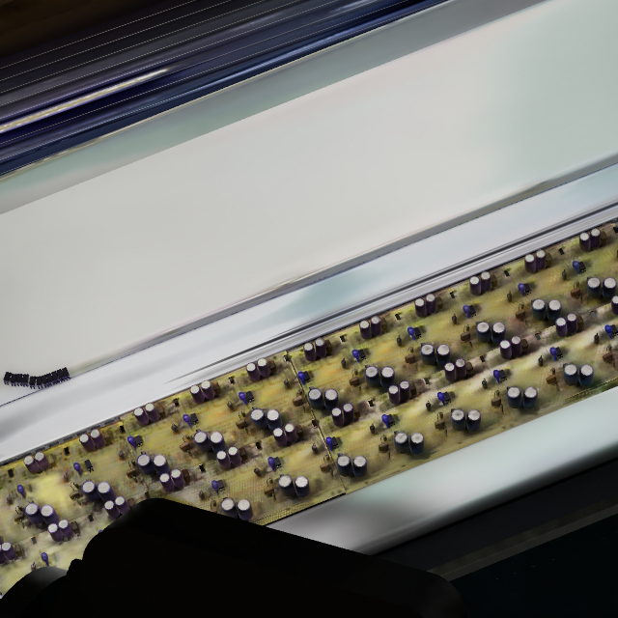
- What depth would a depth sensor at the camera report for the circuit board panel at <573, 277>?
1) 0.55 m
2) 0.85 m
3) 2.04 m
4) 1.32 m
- 3
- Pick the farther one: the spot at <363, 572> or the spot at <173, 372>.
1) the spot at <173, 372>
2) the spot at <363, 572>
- 1
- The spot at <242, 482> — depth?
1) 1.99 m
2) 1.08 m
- 1
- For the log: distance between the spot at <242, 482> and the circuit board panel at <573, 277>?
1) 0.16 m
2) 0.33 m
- 2
